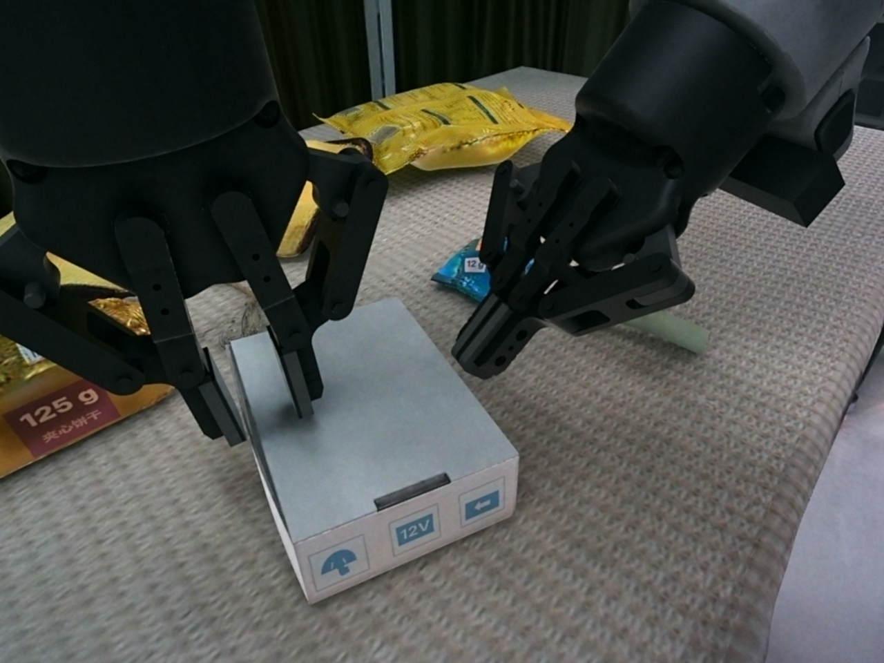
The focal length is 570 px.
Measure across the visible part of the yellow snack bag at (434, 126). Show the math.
True size: about 21.6 cm
Edge pixels: (343, 135), (551, 116)
Apparent size = sqrt((551 - 343)^2 + (135 - 116)^2) = 209 px
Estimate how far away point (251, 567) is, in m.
0.236
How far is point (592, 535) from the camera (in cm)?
24.3
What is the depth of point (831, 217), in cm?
48.4
